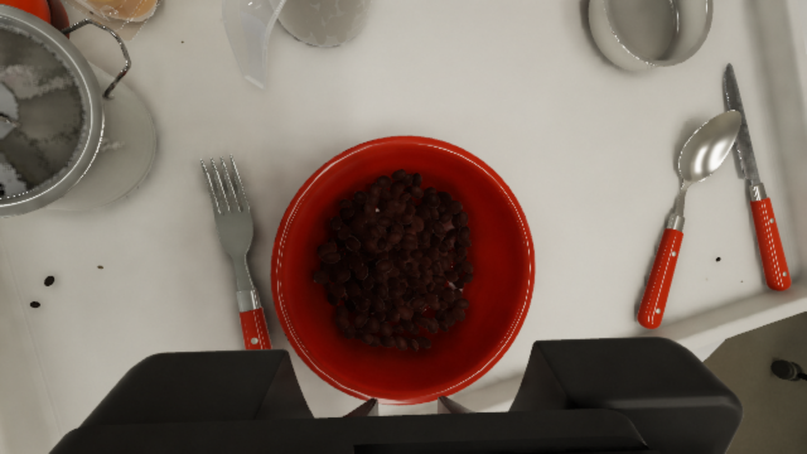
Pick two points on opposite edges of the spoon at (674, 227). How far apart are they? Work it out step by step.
Real size ≈ 18.6 cm
Endpoints: (637, 320), (721, 113)
Size in pixels = √((721 - 637)² + (320 - 113)²) = 223 px
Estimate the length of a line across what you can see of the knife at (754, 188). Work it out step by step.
Real size ≈ 20.8 cm
Endpoints: (725, 67), (780, 291)
Size in pixels = √((780 - 725)² + (291 - 67)²) = 231 px
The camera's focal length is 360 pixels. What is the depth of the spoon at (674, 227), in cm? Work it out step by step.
Distance = focal length × real size / size in pixels = 360 × 18.6 / 223 = 30.0 cm
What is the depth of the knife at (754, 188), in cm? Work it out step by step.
Distance = focal length × real size / size in pixels = 360 × 20.8 / 231 = 32.4 cm
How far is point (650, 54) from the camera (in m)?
0.312
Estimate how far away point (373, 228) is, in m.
0.257
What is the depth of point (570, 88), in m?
0.300
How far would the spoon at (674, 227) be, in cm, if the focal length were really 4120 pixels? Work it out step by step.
Distance = focal length × real size / size in pixels = 4120 × 18.6 / 223 = 343.6 cm
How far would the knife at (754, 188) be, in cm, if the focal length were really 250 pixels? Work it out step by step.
Distance = focal length × real size / size in pixels = 250 × 20.8 / 231 = 22.5 cm
